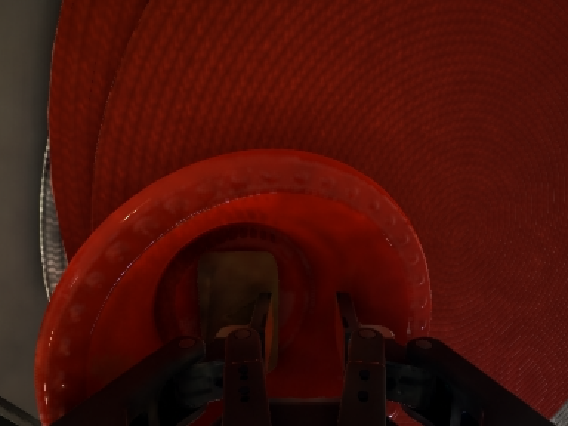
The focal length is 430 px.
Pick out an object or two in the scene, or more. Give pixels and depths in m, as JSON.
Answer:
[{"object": "red place mat", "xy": [88, 73], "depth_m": 0.160}]

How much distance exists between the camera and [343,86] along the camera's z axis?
0.194m

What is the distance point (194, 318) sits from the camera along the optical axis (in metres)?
0.195

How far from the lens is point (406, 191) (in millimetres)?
220

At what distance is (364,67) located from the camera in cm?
19.5

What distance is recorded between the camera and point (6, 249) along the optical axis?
17.8 centimetres

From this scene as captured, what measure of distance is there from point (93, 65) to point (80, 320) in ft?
0.300

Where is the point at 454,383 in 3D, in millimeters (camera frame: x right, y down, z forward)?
(51, 51, 126)

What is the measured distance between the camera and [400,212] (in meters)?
0.163

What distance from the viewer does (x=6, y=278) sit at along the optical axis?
0.591 feet

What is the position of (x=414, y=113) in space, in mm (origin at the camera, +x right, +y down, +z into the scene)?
(65, -50, 211)

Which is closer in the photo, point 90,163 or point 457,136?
point 90,163

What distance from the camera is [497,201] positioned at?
0.245 m

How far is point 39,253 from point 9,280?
0.050ft

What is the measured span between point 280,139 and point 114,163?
0.068 m

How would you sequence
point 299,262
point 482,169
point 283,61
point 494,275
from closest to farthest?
point 283,61 → point 299,262 → point 482,169 → point 494,275

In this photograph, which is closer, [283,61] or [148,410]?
[148,410]

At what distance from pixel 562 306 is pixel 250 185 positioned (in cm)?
26.8
